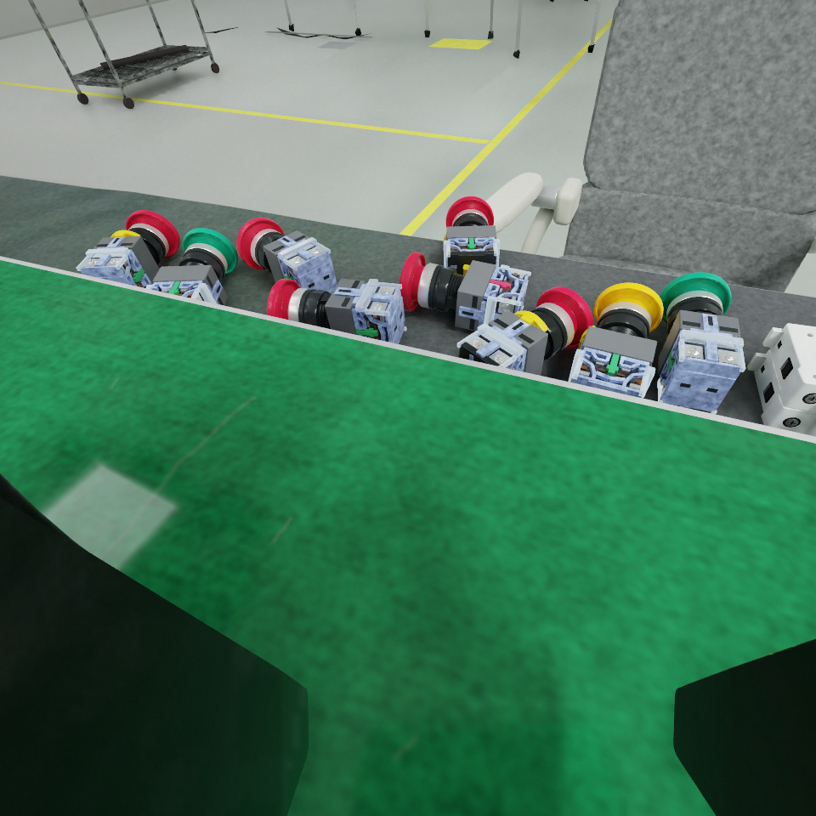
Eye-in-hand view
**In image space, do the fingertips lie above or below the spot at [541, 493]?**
Below.

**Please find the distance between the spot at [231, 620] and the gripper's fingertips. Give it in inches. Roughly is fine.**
3 in.

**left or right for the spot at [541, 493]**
Right.

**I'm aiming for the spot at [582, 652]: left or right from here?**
Right.

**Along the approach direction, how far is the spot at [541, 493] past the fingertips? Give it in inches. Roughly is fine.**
3 in.

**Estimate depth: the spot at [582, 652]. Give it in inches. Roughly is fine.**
5 in.

